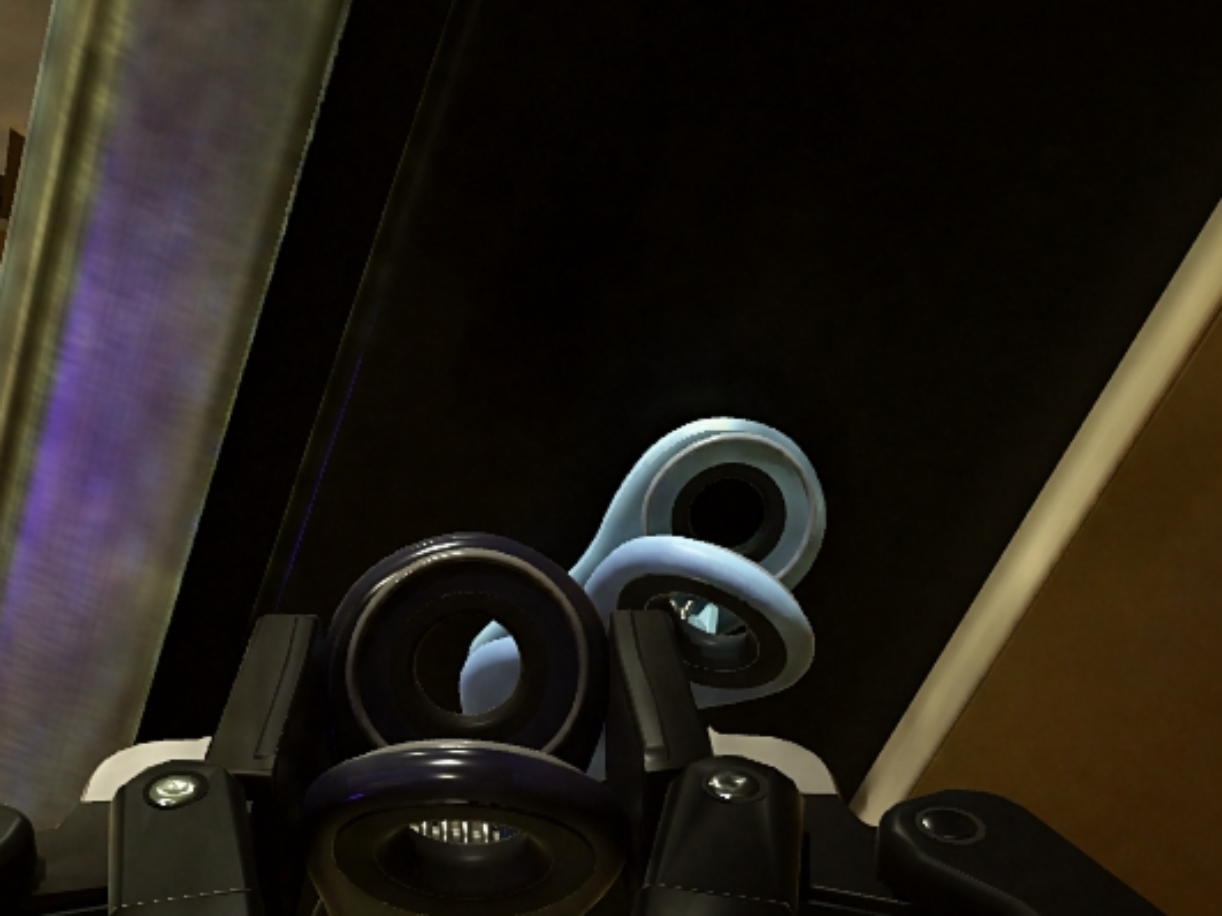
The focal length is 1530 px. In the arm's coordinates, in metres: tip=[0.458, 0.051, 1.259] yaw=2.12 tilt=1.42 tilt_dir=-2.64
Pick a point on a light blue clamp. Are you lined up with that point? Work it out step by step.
Light blue clamp: pixel (650, 562)
Spot straight below the gripper: below the picture
Error right in the picture ≈ 0.026 m
Error up in the picture ≈ 0.035 m
Picture right, in the arm's axes = (cos(yaw), sin(yaw)) = (cos(2.12), sin(2.12)) = (-0.522, 0.853)
Picture up, in the arm's axes = (-sin(yaw), cos(yaw)) = (-0.853, -0.522)
Move = error right × picture right + error up × picture up = 0.026 × (-0.522, 0.853) + 0.035 × (-0.853, -0.522) = (-0.043, 0.004) m
New position = tip + move = (0.458, 0.051) + (-0.043, 0.004) = (0.415, 0.055) m
Distance to move = √((-0.043)² + 0.004²) = 0.043 m
Lined up (within 0.02 m)? 0.043 ≥ 0.02, so no
